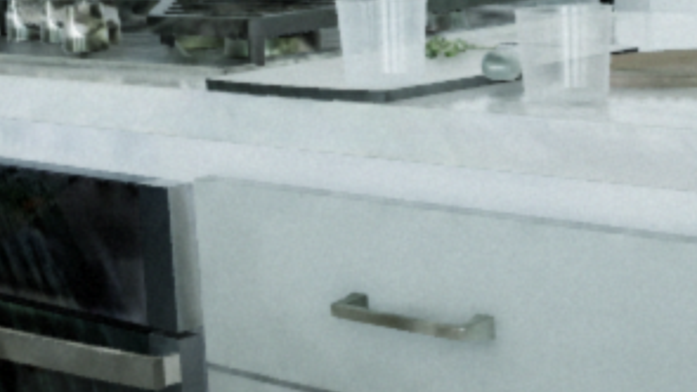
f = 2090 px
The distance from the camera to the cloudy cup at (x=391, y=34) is 1.55 meters.
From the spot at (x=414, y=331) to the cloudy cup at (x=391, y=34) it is 0.22 meters.
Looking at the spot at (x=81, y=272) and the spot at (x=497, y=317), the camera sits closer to the spot at (x=497, y=317).
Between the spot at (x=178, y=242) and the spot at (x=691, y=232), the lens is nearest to the spot at (x=691, y=232).
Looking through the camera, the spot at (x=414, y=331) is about 1.52 meters away.
